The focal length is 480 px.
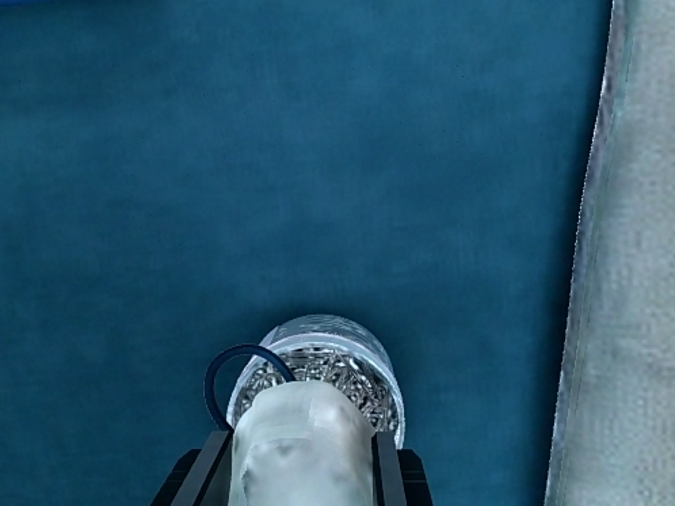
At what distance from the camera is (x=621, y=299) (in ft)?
0.52

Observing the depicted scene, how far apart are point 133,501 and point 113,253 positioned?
10.3cm

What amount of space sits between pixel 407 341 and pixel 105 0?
0.17 meters

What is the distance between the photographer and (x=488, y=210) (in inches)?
6.97

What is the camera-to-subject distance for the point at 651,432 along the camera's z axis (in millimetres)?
160

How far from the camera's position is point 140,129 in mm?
176

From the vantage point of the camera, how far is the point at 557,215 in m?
0.18

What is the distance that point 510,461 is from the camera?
0.19m

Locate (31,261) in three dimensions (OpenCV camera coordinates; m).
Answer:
(-0.116, 0.003, 0.185)

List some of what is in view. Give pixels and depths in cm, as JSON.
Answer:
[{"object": "round tub", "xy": [317, 337], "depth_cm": 15.6}]

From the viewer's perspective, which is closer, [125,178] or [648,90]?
[648,90]

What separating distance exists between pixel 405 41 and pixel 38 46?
131 mm

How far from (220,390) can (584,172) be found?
16.2 centimetres

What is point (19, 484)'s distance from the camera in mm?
199

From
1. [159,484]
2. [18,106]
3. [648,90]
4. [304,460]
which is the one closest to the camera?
[304,460]

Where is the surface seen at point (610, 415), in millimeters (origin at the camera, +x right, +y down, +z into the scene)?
(95, 56, 163)

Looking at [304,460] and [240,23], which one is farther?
[240,23]

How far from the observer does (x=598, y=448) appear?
0.17 meters
